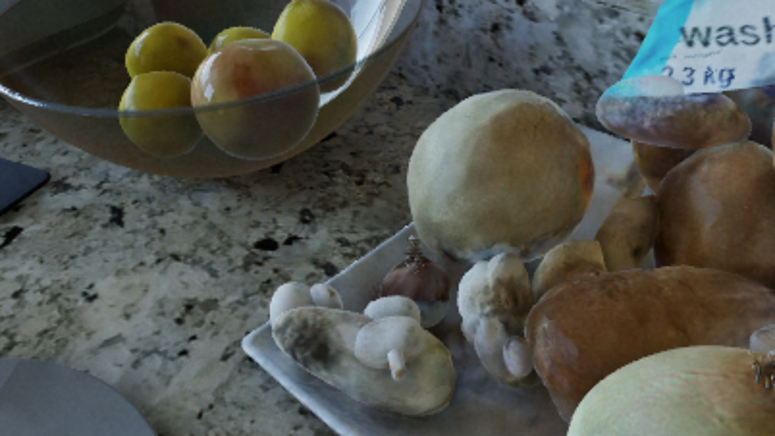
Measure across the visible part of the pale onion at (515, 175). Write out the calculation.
Physical span ≈ 8.8 cm
Edges: (409, 186), (595, 167)
Span in the image = √((595 − 409)² + (186 − 167)²) = 187 px
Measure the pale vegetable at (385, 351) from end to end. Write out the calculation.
Physical span ≈ 7.9 cm
Edges: (272, 329), (452, 365)
Span in the image = √((452 − 272)² + (365 − 329)²) = 184 px
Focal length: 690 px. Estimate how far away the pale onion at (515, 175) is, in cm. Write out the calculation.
Depth = focal length × physical span ÷ span in the image = 690 × 8.8 ÷ 187 = 32.5 cm
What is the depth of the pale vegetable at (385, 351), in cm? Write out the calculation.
Depth = focal length × physical span ÷ span in the image = 690 × 7.9 ÷ 184 = 29.6 cm
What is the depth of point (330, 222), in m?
0.43
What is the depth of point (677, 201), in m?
0.32
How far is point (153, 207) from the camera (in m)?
0.46
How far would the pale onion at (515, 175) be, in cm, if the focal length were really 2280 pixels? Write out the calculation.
Depth = focal length × physical span ÷ span in the image = 2280 × 8.8 ÷ 187 = 107.3 cm
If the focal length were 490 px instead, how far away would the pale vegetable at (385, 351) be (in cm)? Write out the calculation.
Depth = focal length × physical span ÷ span in the image = 490 × 7.9 ÷ 184 = 21.0 cm
